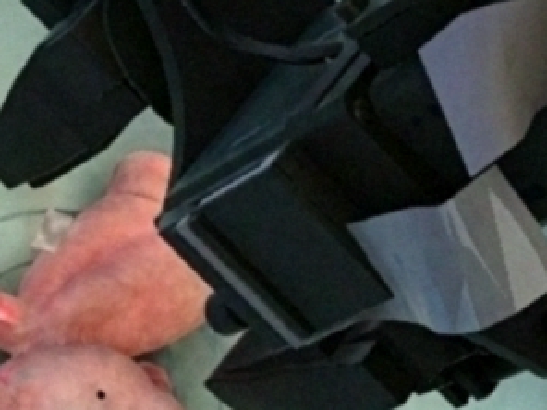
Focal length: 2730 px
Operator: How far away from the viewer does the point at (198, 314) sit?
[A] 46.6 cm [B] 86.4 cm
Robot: A
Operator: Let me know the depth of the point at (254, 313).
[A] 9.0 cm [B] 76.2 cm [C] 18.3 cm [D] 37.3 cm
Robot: D
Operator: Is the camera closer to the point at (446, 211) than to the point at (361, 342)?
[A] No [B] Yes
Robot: B
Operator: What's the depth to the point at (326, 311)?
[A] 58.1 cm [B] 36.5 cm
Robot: B
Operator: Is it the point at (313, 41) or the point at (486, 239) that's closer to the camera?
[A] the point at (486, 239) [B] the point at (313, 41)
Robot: A
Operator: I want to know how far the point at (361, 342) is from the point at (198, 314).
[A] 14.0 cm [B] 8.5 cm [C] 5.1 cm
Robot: C
